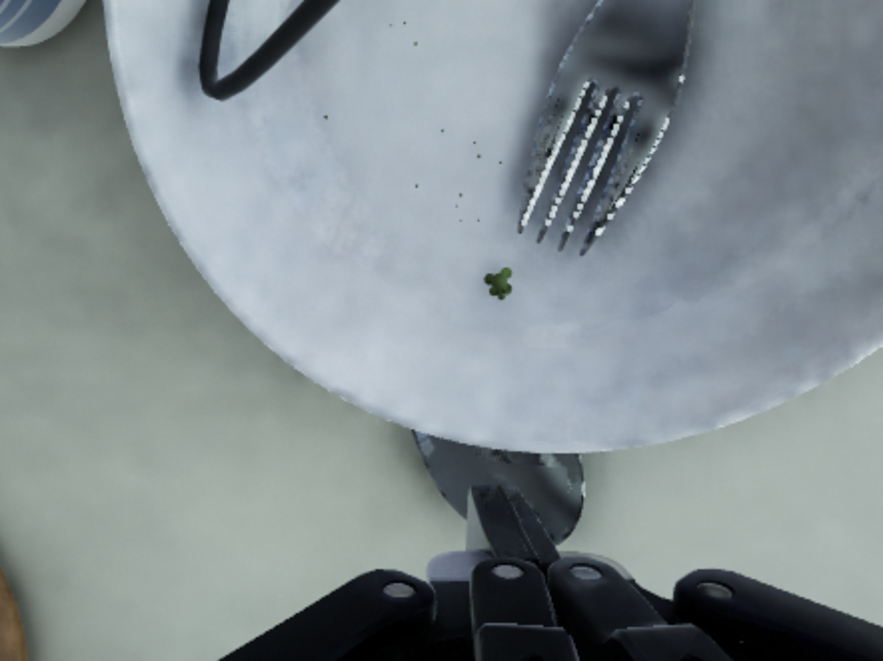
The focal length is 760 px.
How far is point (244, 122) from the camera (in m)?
0.182
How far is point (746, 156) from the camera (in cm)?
17.3
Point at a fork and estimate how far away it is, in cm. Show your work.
Location: (658, 16)
Endpoints: (563, 59), (675, 106)
Size in pixels = √((675 - 563)² + (106 - 59)²) = 121 px
Actual size ≈ 2.7 cm
Distance = focal length × actual size / size in pixels = 760 × 2.7 / 121 = 17.0 cm
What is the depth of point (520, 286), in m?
0.191
